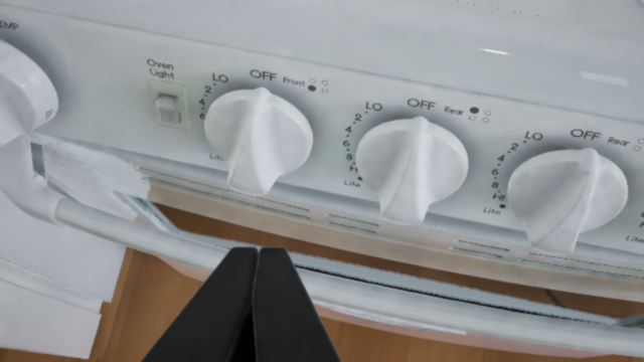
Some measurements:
Distance between end-effector fingertips and the stove knob near <395, 162>, in cm? 21.0 centimeters
Robot, how far forward along the tool axis is the small light switch from your fingertips, in cm? 21.2 centimeters
I need to know whether the surface at <339, 294> is less than 10 centimeters from the hand's fingertips. (Y/N) N
Moving forward 40 centimeters along where it's aimed, does the hand stay short of the surface at <425, 208>? (Y/N) N
